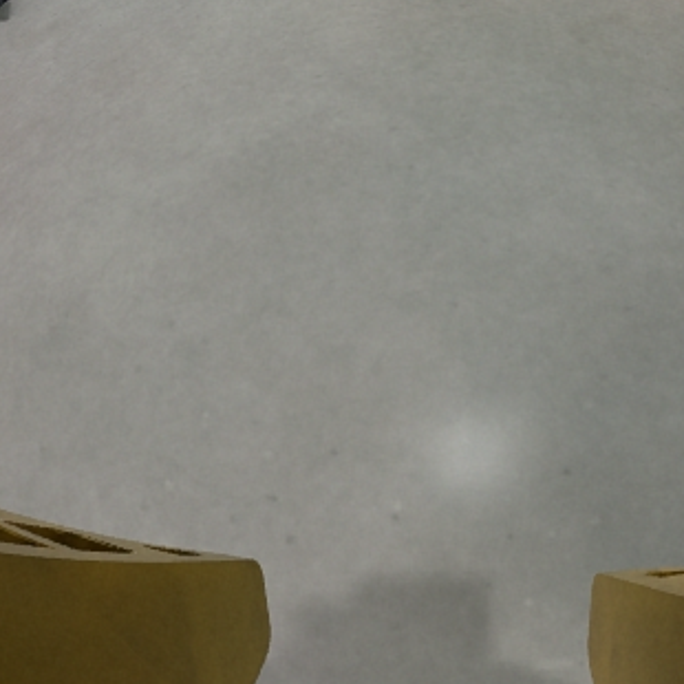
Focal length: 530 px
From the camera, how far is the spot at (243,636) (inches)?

Depth: 2.5 in.

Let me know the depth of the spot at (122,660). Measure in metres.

That's 0.040 m.

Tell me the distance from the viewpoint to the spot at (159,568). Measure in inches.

Somewhere near 1.9 in.

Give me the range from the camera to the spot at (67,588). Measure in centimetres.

Approximately 3.6 cm.

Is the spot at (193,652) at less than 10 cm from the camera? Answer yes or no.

Yes

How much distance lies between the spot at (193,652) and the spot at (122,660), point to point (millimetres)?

I get 13 mm.

